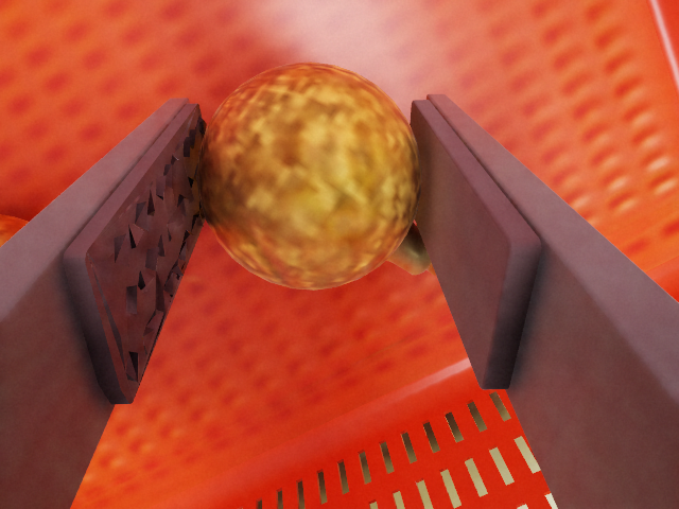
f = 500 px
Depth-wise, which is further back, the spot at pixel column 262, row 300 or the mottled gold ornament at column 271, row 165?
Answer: the spot at pixel column 262, row 300
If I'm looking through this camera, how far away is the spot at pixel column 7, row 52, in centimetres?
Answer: 12.9 cm
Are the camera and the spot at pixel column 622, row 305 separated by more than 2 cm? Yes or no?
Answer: yes
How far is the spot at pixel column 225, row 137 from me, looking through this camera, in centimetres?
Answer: 7.4 cm
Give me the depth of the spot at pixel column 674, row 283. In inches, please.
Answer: 6.0 in
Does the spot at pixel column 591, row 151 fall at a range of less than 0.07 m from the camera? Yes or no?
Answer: no
